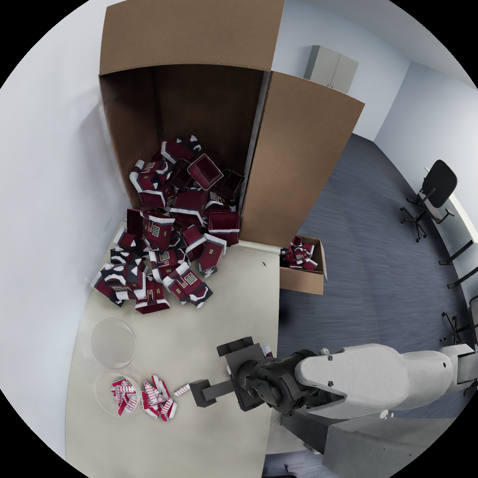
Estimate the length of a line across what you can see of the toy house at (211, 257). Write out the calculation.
Physical span ≈ 12.1 cm
Opposite edges: (207, 277), (216, 237)
Span in the image = sqrt((216 - 207)^2 + (277 - 237)^2) = 41 px
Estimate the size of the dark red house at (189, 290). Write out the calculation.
Physical span ≈ 12.1 cm
Opposite edges: (172, 271), (202, 303)
Span in the image = sqrt((202 - 172)^2 + (303 - 271)^2) = 44 px
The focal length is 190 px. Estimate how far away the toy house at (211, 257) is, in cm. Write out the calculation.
Distance = focal length * physical span / span in the image = 190 * 12.1 / 41 = 56.1 cm
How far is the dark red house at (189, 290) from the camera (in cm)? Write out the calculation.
Distance = focal length * physical span / span in the image = 190 * 12.1 / 44 = 52.2 cm
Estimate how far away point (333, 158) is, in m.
0.368
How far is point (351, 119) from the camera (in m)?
0.286
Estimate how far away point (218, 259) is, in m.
0.547
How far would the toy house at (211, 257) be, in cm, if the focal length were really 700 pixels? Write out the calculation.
Distance = focal length * physical span / span in the image = 700 * 12.1 / 41 = 206.6 cm
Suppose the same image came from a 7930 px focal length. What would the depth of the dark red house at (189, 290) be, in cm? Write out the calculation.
Distance = focal length * physical span / span in the image = 7930 * 12.1 / 44 = 2180.8 cm
